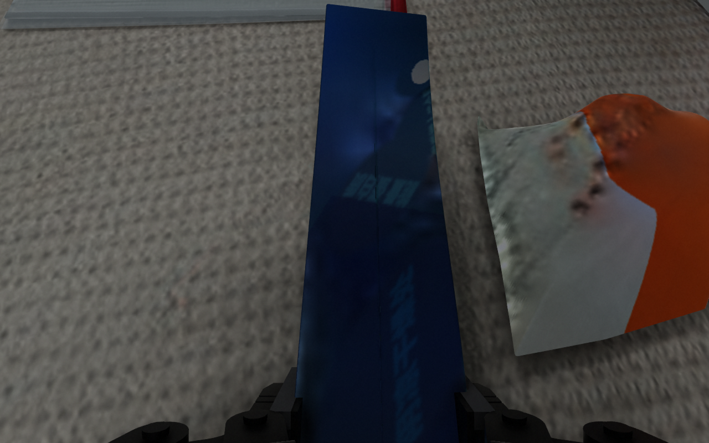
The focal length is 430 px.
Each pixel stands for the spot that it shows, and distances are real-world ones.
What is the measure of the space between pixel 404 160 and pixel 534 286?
7.2 centimetres

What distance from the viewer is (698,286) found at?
16.7 centimetres

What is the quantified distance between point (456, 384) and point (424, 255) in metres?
0.035

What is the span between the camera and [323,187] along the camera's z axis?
13.3cm

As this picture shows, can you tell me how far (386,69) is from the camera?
0.156 m

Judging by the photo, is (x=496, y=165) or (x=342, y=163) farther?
(x=496, y=165)

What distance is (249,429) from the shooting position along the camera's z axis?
86 millimetres

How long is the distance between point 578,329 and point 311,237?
10.8 cm

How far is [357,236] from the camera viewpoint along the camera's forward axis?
126 millimetres

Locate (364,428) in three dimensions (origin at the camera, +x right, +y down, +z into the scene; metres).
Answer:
(0.002, 0.050, 0.104)

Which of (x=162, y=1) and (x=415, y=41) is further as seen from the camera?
(x=162, y=1)

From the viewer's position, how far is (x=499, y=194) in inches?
7.28

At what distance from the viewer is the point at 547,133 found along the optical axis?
185 mm

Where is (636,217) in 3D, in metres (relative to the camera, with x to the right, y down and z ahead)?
(0.105, -0.001, 0.160)

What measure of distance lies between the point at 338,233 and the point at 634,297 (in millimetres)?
118

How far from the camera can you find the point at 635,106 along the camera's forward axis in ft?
0.574

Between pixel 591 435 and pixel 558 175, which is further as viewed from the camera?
pixel 558 175
